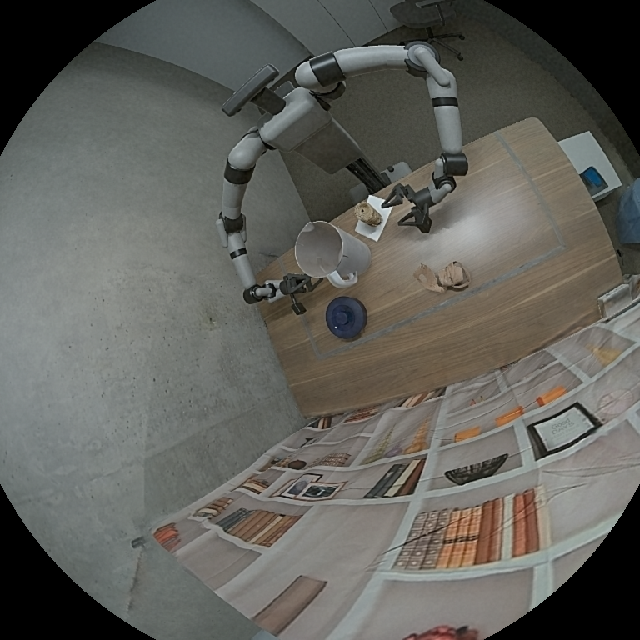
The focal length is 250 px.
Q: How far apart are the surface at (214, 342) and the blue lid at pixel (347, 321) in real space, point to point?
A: 52.7 centimetres
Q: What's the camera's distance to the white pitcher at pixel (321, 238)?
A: 78.8 centimetres
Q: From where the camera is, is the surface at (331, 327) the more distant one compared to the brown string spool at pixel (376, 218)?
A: yep
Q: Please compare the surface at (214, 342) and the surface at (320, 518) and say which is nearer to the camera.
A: the surface at (320, 518)
